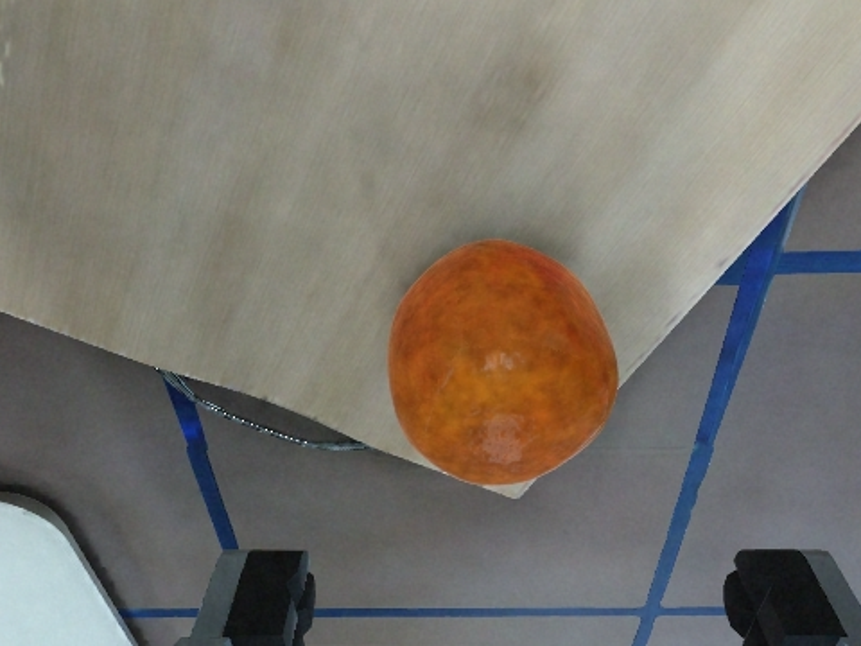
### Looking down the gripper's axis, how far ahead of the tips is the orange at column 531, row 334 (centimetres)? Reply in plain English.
Projected onto the approach axis, the distance from the fingertips to the orange at column 531, row 334 comes to 6.2 cm.

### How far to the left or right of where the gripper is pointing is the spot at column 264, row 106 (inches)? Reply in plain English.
Relative to the jaws, the side-to-side position of the spot at column 264, row 106 is 2.8 in left.

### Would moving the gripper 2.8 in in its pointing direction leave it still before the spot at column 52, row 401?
yes

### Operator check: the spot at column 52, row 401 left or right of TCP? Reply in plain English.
For alignment with the spot at column 52, row 401, the direction of travel is left.

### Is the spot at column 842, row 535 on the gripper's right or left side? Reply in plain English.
Measured against the claw, the spot at column 842, row 535 lies right.

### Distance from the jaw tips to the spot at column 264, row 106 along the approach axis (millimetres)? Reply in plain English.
Moving straight along its axis, the tool tip reaches the level of the spot at column 264, row 106 after 120 mm.

